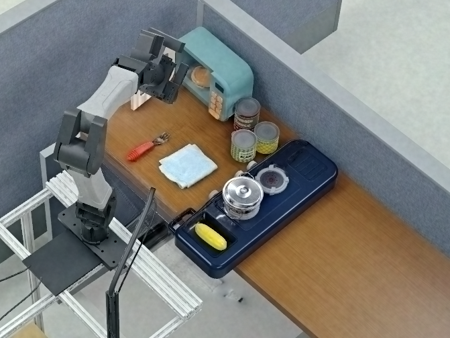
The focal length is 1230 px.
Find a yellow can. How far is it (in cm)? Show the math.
Pixel: (271, 134)
Edge pixels: (266, 121), (266, 153)
Size in the image = 153 - 121 = 32 px
True size ≈ 8.1 cm
Depth = focal length * true size / size in the image = 1230 * 8.1 / 32 = 311.3 cm
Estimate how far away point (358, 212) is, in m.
2.97
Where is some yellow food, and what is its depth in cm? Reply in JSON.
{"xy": [218, 244], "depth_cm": 284.4}
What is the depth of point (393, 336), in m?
2.75
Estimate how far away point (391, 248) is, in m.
2.91
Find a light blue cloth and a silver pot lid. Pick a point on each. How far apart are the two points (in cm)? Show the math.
Light blue cloth: pixel (186, 172), depth ≈ 302.5 cm
Silver pot lid: pixel (242, 187), depth ≈ 289.2 cm
Difference in the image plane ≈ 13.5 cm
Depth difference = 302.5 - 289.2 = 13.3 cm
Distance = sqrt(difference in the image plane^2 + depth difference^2) = sqrt(13.5^2 + 13.3^2) = 19.0 cm
